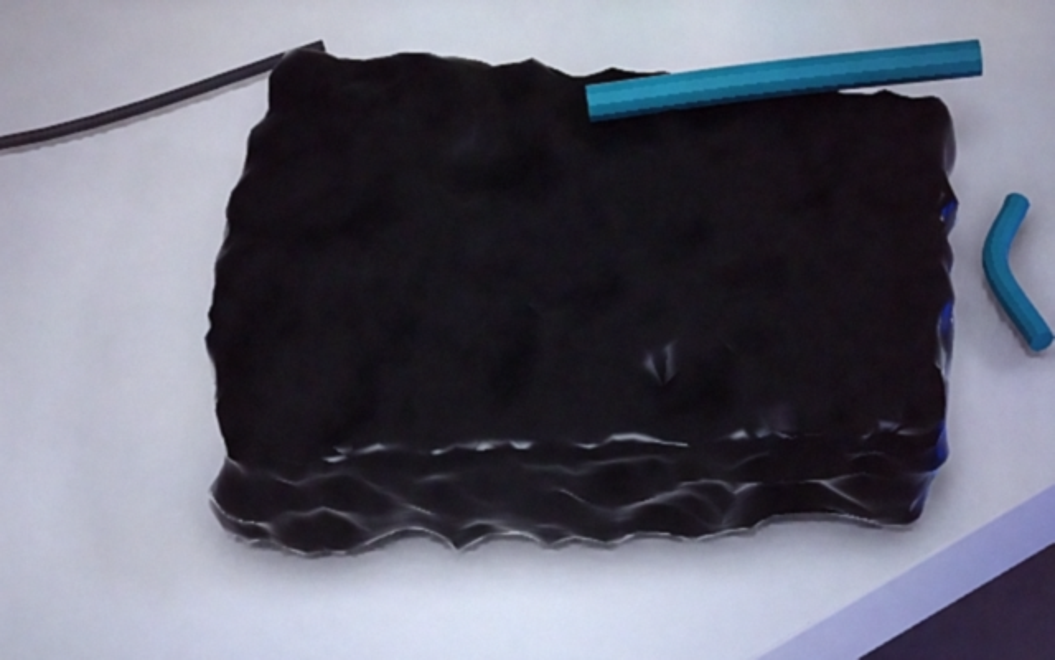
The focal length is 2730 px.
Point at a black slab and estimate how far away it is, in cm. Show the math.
Pixel: (739, 243)
Opposite edges: (211, 302), (954, 293)
Apparent size = sqrt((954 - 211)**2 + (302 - 293)**2) = 743 px
Actual size ~ 18.8 cm
Distance = focal length * actual size / apparent size = 2730 * 18.8 / 743 = 69.1 cm
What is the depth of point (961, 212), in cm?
76.2
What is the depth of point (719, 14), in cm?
82.9
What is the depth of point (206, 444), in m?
0.733
